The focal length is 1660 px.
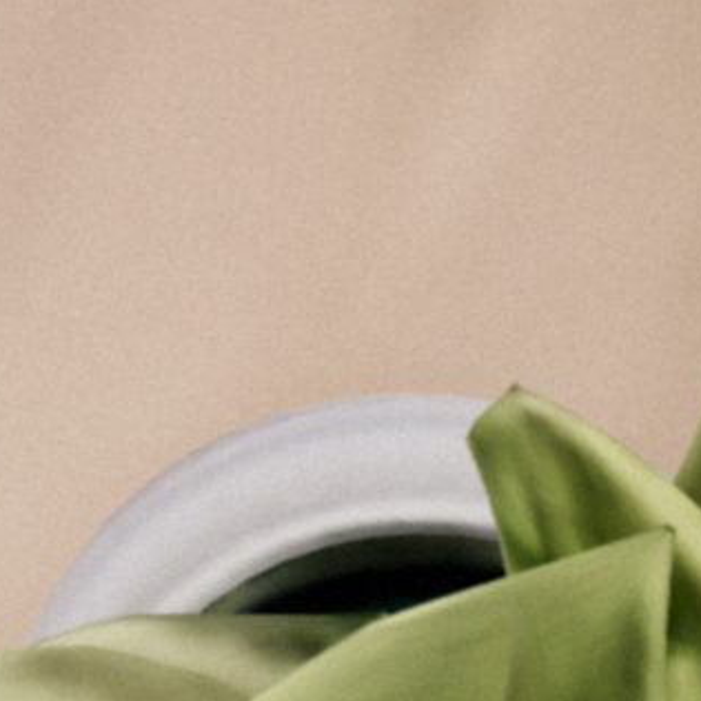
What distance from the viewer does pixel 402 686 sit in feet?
0.280

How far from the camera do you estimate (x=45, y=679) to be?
9.7 cm

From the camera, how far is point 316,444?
0.124m

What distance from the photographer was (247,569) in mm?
117

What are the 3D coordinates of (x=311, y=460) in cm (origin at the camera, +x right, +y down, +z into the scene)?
(-0.3, 0.8, 12.2)

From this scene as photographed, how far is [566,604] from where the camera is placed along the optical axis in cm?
8.2

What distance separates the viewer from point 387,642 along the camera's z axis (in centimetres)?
8.3

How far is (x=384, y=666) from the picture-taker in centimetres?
8.4

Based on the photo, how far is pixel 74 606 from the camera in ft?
0.408

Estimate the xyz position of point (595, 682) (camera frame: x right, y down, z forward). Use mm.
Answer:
(13, 17, 85)

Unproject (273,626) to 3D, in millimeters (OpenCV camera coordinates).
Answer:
(-5, 17, 100)

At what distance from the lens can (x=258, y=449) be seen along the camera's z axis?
4.97 inches
